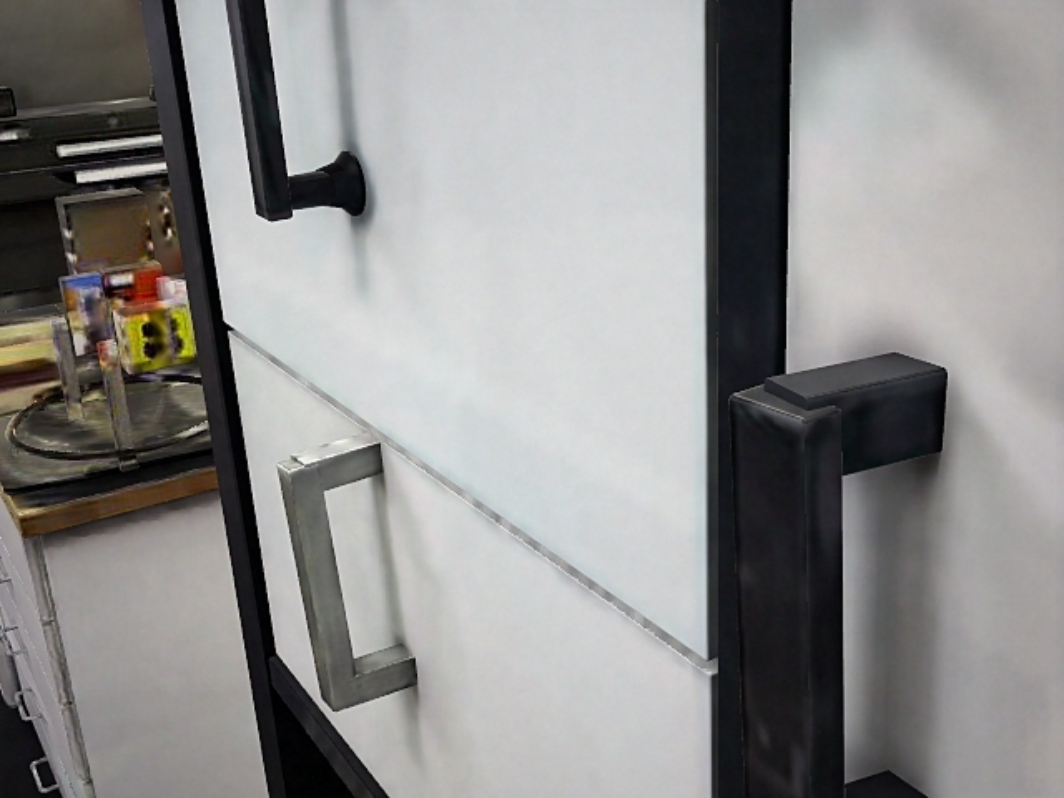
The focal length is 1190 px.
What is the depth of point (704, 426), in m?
0.234
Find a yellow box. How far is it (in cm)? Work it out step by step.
Location: (152, 338)
Opposite edges: (118, 342), (189, 330)
Size in the image = √((189 - 118)² + (342 - 330)²) = 72 px
Actual size ≈ 13.2 cm
Distance from the camera = focal length × actual size / size in the image = 1190 × 13.2 / 72 = 218.2 cm
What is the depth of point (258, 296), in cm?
46.5
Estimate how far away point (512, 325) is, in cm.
29.1
